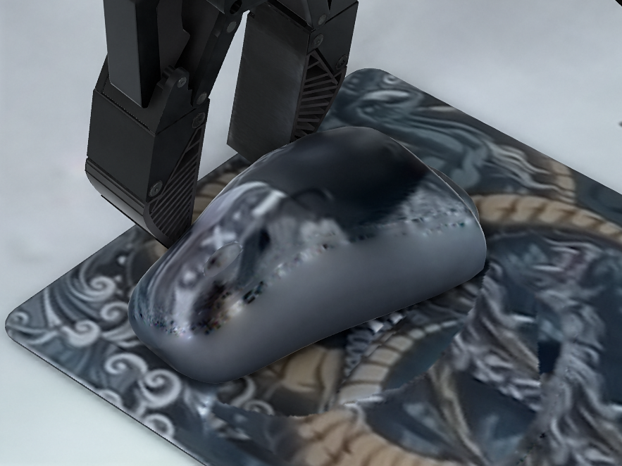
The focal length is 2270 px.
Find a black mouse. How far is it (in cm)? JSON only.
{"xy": [284, 258], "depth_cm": 71.1}
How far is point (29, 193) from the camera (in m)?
0.79
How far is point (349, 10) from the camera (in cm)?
73.6
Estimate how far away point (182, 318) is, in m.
0.71
